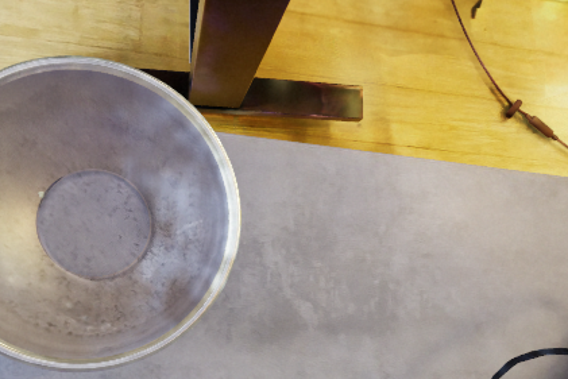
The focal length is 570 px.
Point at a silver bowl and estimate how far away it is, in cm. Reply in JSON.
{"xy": [107, 228], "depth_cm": 43.8}
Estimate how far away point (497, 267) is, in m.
0.556
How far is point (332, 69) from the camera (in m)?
1.310
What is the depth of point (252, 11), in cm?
70.5
